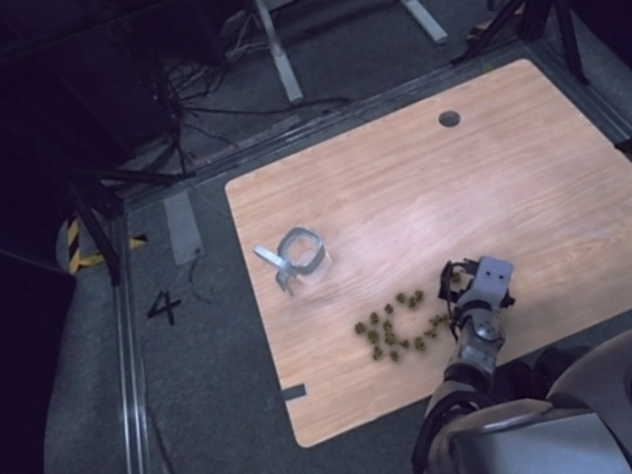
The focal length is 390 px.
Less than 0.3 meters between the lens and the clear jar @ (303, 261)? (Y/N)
N
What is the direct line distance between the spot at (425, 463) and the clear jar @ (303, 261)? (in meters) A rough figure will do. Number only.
0.48
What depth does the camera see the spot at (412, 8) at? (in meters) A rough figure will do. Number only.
2.00
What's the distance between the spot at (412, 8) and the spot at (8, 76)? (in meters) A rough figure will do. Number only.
1.80
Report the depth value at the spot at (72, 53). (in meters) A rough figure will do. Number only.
1.49
